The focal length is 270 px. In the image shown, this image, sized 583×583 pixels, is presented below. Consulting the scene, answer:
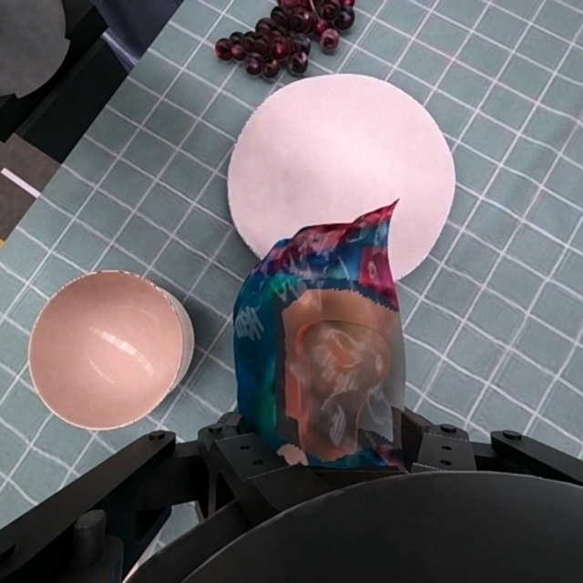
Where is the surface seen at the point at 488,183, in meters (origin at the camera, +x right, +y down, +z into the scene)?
(0.194, -0.106, 0.262)

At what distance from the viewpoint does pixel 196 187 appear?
269 millimetres

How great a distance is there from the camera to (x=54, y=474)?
0.24 metres

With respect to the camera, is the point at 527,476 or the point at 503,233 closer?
the point at 527,476

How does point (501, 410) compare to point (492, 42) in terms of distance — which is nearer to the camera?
point (501, 410)

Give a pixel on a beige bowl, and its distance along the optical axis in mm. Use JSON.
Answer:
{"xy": [90, 335], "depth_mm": 236}

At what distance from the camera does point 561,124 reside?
10.38 inches

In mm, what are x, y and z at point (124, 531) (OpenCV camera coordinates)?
(-41, 58, 65)

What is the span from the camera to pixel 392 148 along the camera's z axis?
10.15 inches

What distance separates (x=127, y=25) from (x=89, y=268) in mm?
396

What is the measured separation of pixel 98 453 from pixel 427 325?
1.070 feet

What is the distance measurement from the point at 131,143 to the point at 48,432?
11.51 inches

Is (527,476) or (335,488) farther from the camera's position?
(335,488)

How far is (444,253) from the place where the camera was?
25.5cm

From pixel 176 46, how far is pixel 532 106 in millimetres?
377

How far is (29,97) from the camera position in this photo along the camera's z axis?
0.28 m

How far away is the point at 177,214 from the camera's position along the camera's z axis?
10.50 inches

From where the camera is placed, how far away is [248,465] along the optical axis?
0.204 feet
